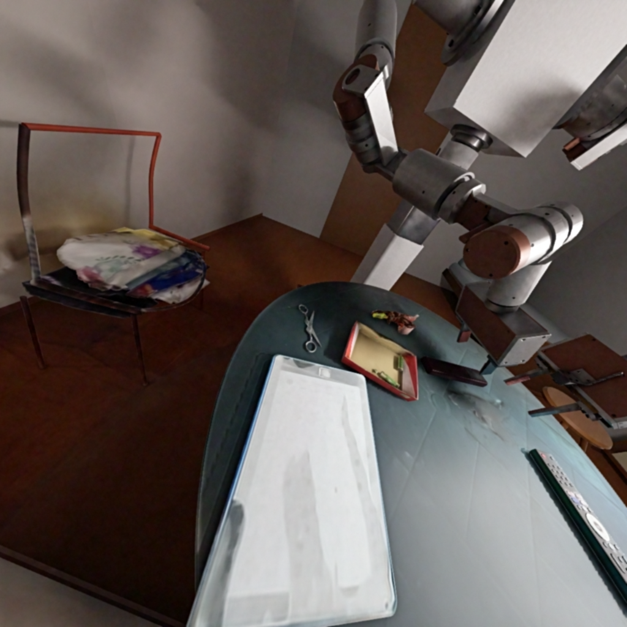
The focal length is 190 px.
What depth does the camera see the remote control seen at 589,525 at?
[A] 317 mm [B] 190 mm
[A]
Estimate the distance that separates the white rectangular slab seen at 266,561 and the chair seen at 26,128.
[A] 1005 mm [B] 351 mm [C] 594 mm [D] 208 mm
[A]
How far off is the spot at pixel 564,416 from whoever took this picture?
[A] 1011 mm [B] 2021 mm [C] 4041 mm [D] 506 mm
[A]
